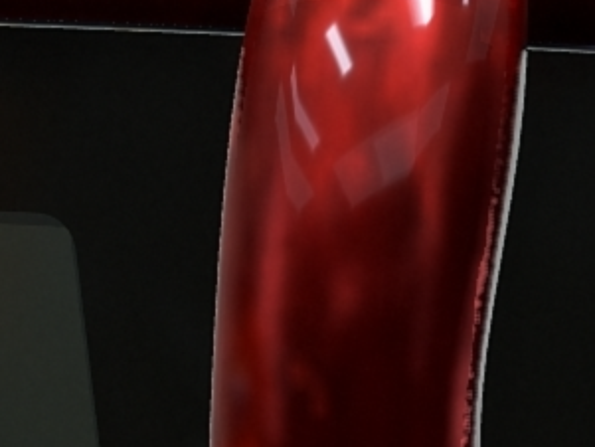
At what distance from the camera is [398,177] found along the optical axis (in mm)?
91

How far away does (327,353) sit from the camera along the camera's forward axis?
3.64 inches

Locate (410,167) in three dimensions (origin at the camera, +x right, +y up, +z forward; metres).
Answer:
(0.008, 0.004, 0.091)

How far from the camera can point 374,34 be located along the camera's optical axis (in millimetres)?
93

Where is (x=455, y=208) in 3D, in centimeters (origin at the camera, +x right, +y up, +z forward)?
(1.2, 0.1, 9.2)

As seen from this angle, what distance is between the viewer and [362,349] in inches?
3.63

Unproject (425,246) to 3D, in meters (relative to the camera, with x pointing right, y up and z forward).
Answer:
(0.009, -0.002, 0.092)

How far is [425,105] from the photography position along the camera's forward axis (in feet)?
0.30

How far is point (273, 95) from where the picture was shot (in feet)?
0.31

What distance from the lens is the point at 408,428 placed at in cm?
9.4

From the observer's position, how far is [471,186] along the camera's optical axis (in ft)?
0.30

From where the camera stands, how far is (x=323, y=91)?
9.3cm
